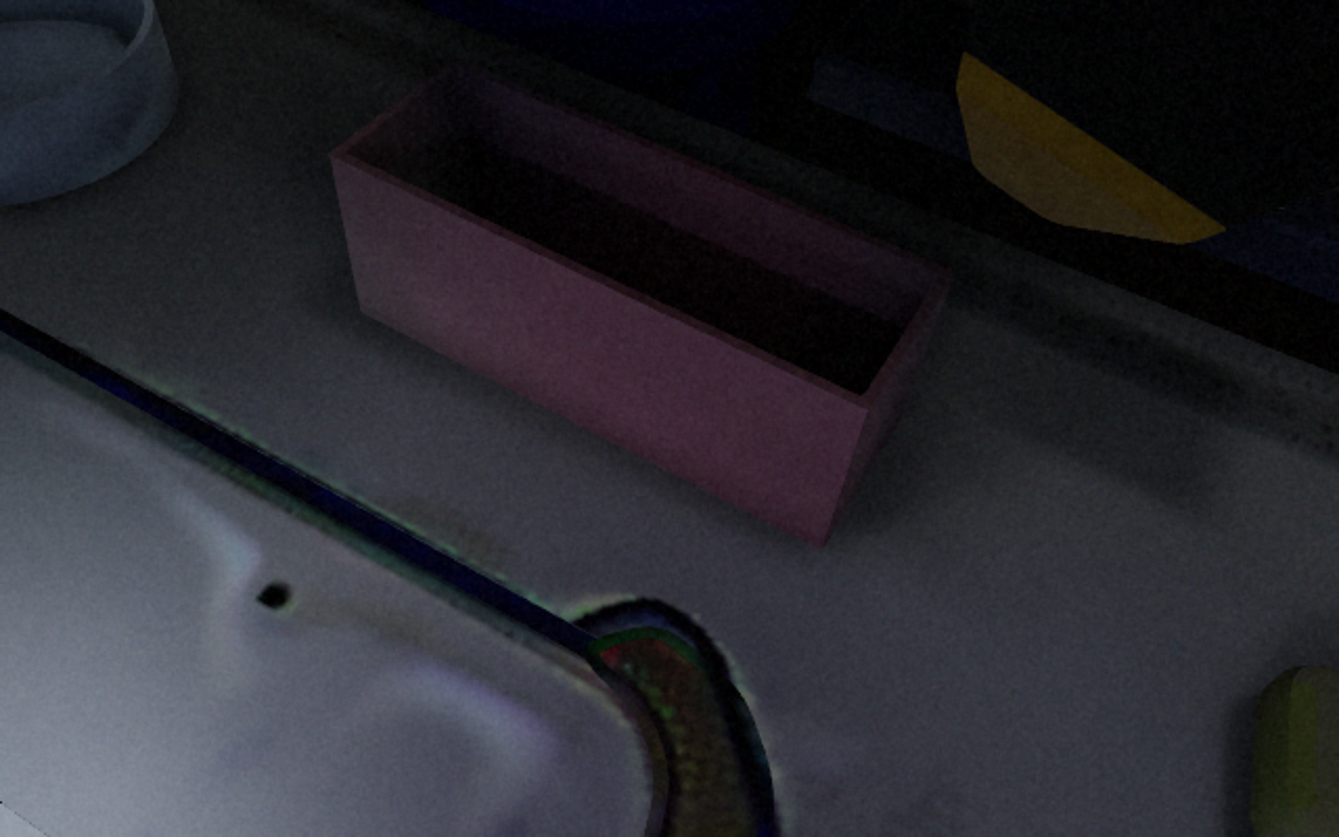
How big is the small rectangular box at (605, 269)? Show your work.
Physical size ≈ 9.8 cm
Opposite edges: (347, 140), (901, 417)
Size in the image = √((901 − 347)² + (417 − 140)²) = 619 px
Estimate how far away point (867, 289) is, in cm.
17.9
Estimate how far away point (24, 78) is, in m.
0.24
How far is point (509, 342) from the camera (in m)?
0.18
